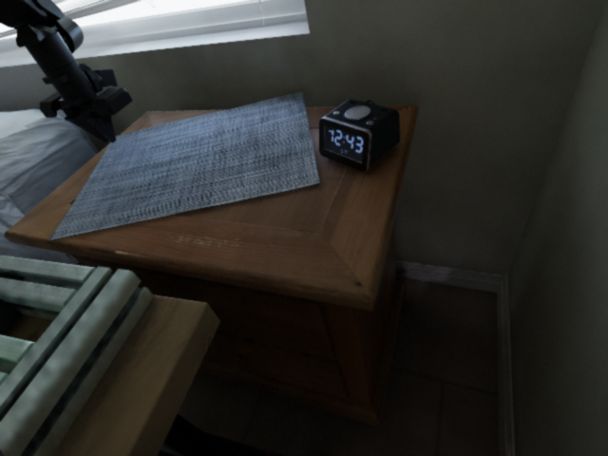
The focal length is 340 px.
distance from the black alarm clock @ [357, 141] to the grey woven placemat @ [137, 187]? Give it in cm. 39.9 cm
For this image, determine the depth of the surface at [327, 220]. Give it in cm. 46.4 cm
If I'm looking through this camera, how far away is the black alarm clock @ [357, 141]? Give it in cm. 49.7 cm
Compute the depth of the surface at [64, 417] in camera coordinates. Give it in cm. 22.8 cm
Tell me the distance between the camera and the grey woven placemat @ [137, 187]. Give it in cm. 61.8 cm
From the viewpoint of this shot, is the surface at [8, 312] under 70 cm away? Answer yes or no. yes
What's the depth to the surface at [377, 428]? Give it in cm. 84.3 cm
